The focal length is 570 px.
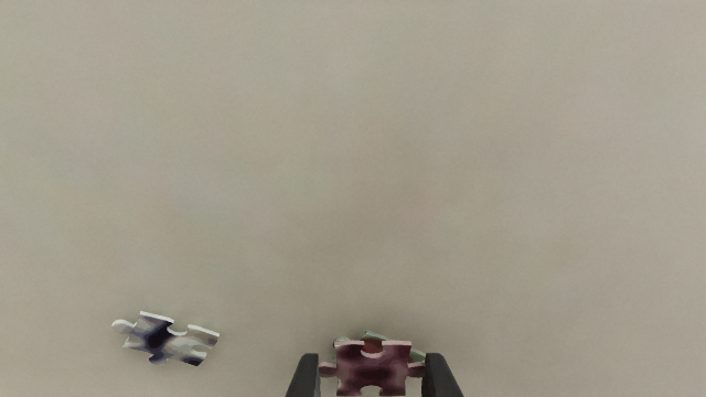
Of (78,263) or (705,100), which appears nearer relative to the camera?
(705,100)

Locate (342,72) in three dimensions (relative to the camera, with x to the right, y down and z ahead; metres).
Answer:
(-0.002, -0.021, 0.093)

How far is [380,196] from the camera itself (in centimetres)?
11.1

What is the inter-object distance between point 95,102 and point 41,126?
12mm

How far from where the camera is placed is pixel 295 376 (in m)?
0.111

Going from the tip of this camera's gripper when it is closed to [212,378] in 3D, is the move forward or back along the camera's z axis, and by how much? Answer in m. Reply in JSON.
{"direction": "forward", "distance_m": 0.034}

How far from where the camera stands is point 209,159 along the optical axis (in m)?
0.105

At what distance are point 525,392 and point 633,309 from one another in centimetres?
4.3

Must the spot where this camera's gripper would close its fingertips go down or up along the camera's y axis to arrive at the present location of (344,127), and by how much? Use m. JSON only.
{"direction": "up", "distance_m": 0.049}

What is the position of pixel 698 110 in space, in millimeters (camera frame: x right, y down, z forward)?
(60, -15, 99)

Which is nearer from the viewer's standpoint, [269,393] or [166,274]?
[166,274]

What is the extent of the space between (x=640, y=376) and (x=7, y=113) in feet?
0.543

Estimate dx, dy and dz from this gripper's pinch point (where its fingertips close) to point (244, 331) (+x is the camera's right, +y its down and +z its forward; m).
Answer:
(-0.031, -0.004, 0.019)

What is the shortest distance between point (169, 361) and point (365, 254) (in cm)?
6.6

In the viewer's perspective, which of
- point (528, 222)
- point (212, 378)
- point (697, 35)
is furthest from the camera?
point (212, 378)

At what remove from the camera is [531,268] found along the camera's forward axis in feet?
0.416

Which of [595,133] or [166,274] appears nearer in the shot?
[595,133]

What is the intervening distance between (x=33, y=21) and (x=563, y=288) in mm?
117

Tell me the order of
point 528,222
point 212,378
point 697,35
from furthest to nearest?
point 212,378 > point 528,222 > point 697,35

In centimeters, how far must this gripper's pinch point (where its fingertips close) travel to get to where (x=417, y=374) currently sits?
1.0

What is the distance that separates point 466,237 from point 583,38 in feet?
0.154

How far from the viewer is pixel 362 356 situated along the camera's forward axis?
0.382 feet

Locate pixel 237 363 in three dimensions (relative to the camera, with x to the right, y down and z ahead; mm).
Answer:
(-31, 44, 152)

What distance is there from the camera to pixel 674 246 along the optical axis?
12.2cm

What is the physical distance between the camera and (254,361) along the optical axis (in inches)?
5.96

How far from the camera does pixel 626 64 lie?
92 mm

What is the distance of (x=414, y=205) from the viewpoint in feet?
0.371
